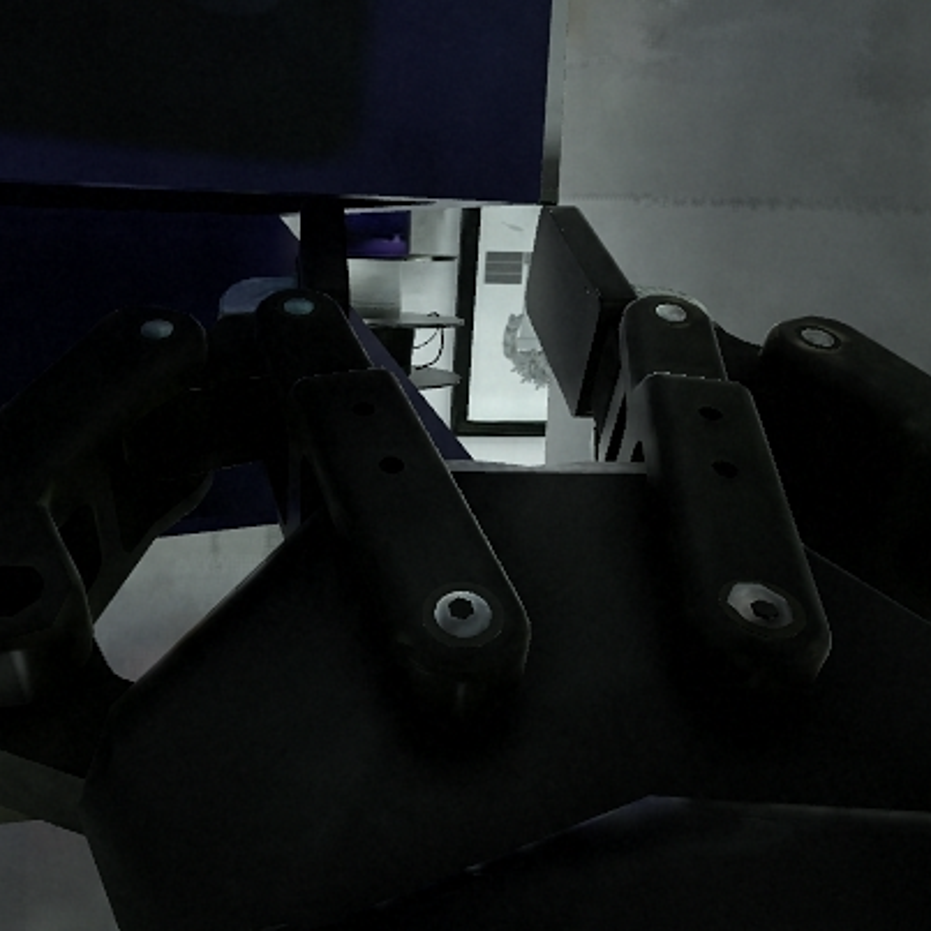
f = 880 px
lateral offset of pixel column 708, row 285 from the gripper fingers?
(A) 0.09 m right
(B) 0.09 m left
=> (A) 0.09 m right
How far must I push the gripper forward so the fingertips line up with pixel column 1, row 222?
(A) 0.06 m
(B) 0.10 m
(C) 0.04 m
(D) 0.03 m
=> (A) 0.06 m
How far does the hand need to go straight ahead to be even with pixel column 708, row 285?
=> 0.06 m
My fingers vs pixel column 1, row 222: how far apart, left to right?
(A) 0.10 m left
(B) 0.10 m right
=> (A) 0.10 m left
